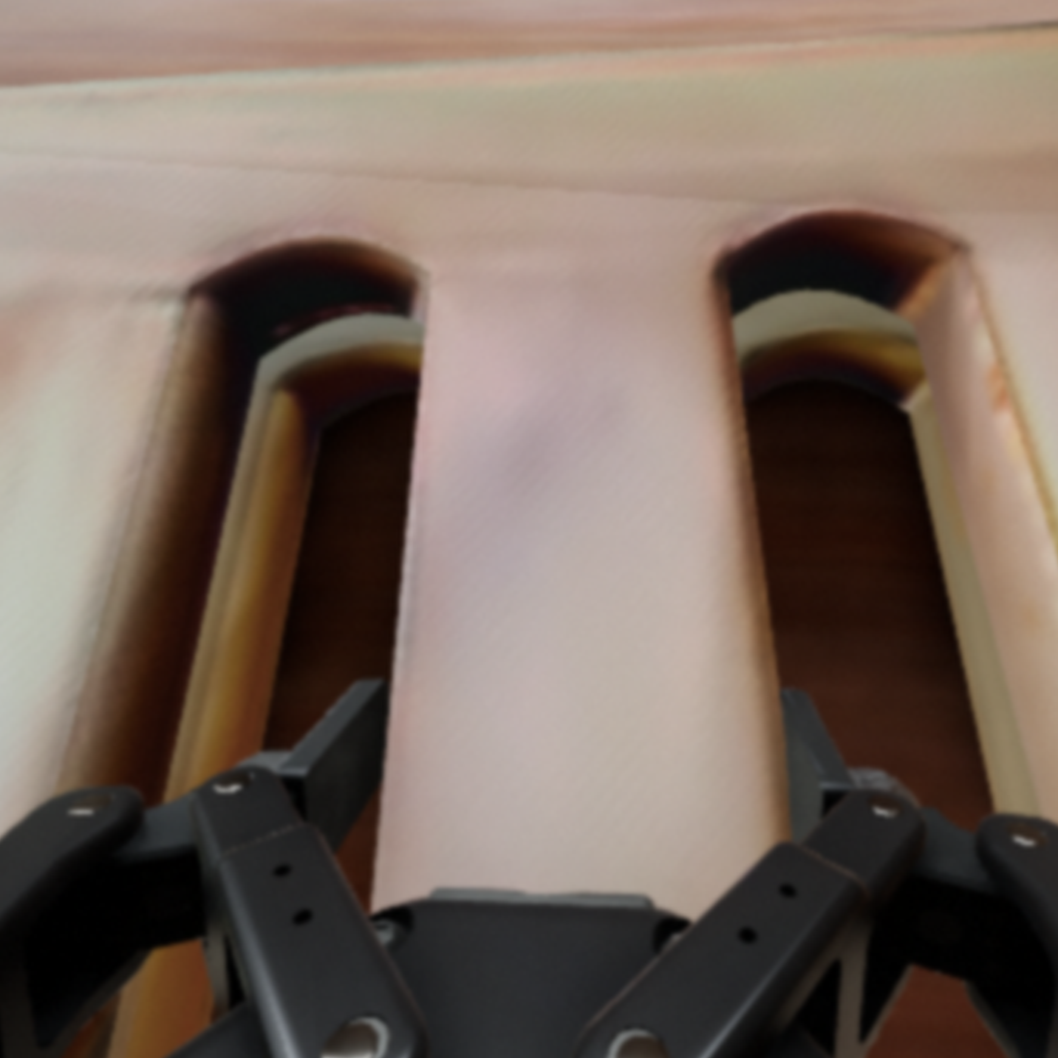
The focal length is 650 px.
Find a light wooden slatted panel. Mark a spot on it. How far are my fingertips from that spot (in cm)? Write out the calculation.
Where the fingertips would meet: at (584, 700), depth ≈ 16.1 cm
Light wooden slatted panel: at (242, 589), depth ≈ 19.4 cm
Ahead = object depth − fingertip depth = 19.4 − 16.1 = 3.3 cm
Right of the fingertips ≈ -10.4 cm
Down from the fingertips ≈ -2.1 cm
Distance = √(ahead² + right² + down²) = √(3.3² + (-10.4)² + (-2.1)²) = 11.1 cm
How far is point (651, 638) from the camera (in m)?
0.144
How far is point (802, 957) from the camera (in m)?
0.070
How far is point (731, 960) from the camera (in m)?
0.069
